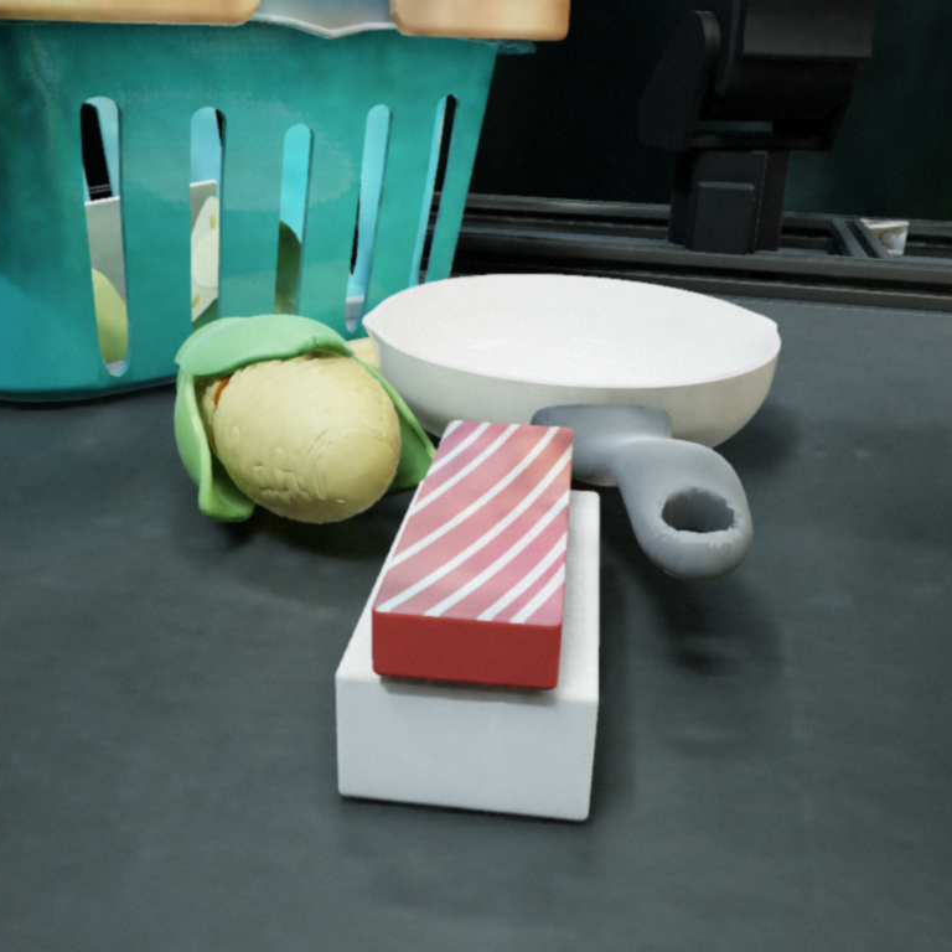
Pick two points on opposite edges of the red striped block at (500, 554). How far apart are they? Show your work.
True size ≈ 2.5 cm
Edge pixels: (395, 548), (566, 559)
Size in pixels = √((566 - 395)² + (559 - 548)²) = 171 px
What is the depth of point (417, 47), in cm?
33.0
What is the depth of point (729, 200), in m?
0.484
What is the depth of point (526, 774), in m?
0.140
